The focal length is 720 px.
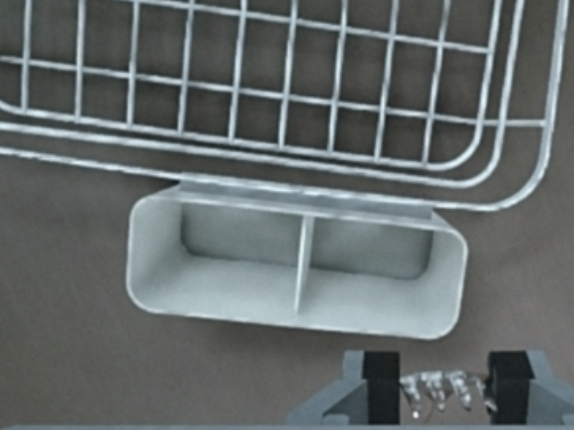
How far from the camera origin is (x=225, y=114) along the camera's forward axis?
42.3 cm

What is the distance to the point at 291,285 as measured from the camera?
391mm

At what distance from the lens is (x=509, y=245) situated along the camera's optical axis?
1.374 ft

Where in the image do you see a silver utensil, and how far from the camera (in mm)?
(438, 394), 167 mm

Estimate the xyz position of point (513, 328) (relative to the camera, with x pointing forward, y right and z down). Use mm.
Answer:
(425, 138, 69)

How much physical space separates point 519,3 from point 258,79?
0.489 feet

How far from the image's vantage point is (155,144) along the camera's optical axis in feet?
1.217

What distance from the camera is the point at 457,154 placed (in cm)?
41.5

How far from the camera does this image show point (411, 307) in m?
0.371

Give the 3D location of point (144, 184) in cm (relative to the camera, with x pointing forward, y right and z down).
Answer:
(43.1, -8.0, -1.7)

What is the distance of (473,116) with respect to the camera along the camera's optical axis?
0.412 m

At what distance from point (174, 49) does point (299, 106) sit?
75 millimetres

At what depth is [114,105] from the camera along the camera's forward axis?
42.7 cm

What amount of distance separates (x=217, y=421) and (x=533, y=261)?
0.216 m

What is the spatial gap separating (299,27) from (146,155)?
113 mm
